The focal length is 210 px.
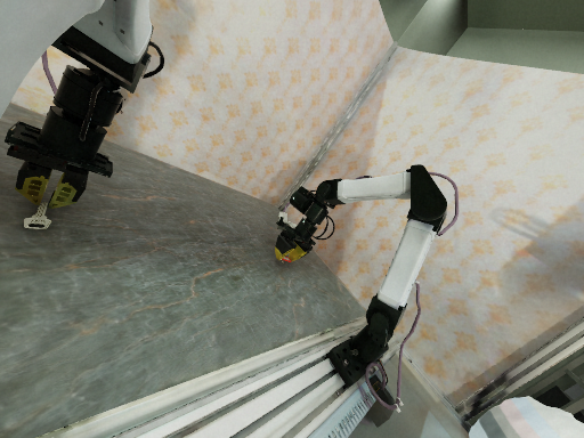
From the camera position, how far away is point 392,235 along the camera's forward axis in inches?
31.74

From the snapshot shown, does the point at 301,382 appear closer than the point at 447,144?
Yes

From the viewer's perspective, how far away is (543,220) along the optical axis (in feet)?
1.875

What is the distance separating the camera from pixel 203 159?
32.30 inches

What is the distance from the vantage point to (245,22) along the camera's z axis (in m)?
0.636

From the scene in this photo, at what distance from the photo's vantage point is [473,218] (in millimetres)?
665

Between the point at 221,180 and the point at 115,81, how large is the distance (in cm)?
65.1

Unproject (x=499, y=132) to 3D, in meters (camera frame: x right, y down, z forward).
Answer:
(0.661, -0.275, 0.668)

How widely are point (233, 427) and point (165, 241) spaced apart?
33.1cm

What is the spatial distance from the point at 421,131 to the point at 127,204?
3.238 feet

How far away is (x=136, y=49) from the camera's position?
0.237 m

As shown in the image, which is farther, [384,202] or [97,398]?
[384,202]

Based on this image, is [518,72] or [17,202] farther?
[518,72]

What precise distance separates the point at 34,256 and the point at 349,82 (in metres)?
1.139

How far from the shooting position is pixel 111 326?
0.256 m

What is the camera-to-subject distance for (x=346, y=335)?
23.23 inches

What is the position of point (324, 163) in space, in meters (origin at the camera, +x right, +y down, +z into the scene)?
(0.171, -0.291, 1.100)
